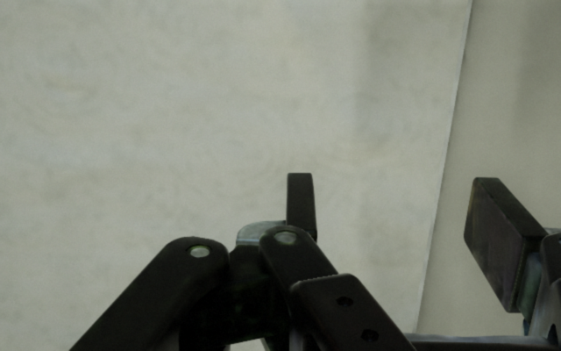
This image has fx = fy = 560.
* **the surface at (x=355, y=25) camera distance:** 185 millimeters
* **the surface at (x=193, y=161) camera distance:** 204 millimeters
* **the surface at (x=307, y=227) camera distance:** 131 millimeters
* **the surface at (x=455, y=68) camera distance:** 191 millimeters
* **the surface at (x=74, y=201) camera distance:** 211 millimeters
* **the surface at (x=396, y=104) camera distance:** 196 millimeters
